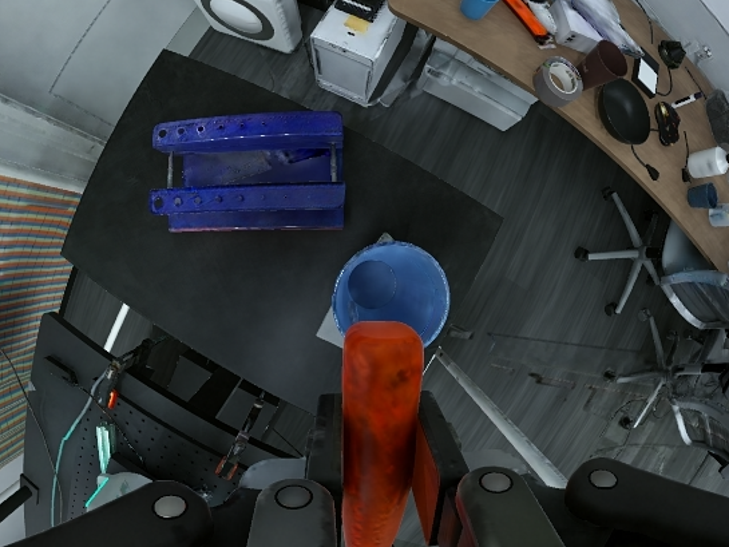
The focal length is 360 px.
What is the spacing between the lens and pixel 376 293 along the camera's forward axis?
39.7 centimetres

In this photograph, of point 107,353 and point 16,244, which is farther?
point 16,244

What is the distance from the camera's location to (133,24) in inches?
36.90

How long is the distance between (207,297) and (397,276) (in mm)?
219

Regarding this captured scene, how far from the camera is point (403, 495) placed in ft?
0.249

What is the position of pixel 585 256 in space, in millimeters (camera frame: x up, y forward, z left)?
(66, 1375, -976)

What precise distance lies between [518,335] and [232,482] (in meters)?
1.307

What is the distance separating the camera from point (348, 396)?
75 millimetres

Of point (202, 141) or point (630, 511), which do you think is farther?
point (202, 141)

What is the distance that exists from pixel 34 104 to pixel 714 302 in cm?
237.6

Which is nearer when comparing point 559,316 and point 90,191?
point 90,191

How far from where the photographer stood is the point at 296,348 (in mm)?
400

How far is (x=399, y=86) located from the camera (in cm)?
131.3

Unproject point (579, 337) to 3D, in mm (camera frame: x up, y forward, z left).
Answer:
(-313, 1482, -1030)

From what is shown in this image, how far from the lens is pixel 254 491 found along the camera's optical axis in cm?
5.2

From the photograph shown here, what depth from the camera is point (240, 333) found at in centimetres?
39.3

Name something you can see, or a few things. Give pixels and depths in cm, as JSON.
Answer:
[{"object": "air purifier", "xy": [245, 3], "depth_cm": 92.3}, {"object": "chair", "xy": [704, 304], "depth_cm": 85.5}, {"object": "blue tool holder", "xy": [289, 163], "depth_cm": 38.2}, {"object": "orange handled screwdriver", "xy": [381, 347], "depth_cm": 7.1}]

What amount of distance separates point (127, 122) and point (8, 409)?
1.658 m
